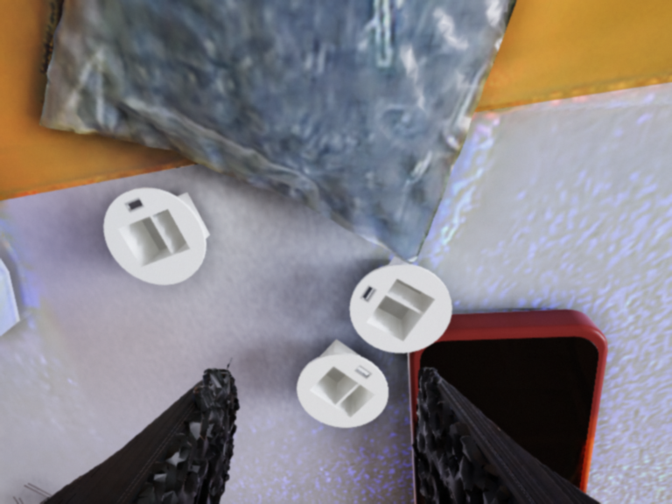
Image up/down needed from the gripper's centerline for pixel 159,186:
up
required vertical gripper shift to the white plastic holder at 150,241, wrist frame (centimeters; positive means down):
-0.7
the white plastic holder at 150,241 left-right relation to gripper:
left
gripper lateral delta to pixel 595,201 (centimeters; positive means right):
+8.5
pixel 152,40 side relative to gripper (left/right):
left
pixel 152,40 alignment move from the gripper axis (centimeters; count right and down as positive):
(-4.5, -6.9)
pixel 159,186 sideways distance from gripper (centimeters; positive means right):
-5.6
